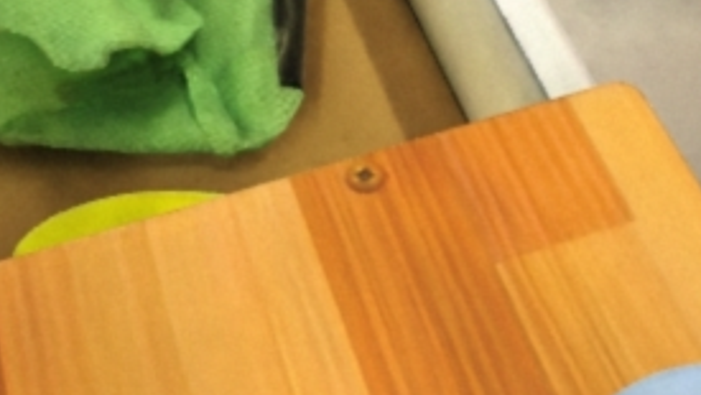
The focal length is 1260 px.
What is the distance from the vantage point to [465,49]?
352mm

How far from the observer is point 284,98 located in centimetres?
38.5

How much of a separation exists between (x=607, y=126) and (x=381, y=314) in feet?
0.212

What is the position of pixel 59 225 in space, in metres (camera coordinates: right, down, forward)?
(-0.074, 0.007, 0.338)

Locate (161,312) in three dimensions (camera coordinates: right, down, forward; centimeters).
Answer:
(-3.5, 2.1, 24.0)

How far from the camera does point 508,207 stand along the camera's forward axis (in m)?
0.248

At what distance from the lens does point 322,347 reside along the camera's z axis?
0.759 feet

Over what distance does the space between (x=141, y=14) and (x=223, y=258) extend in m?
0.163

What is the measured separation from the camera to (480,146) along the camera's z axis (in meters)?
0.259

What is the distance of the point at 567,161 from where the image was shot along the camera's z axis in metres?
0.254

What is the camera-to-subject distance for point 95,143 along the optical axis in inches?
15.31

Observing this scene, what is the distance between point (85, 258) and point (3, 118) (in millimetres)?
168

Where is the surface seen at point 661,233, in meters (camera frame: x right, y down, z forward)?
(0.060, 0.007, 0.240)

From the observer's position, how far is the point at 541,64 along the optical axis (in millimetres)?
290

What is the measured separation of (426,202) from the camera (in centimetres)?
25.1
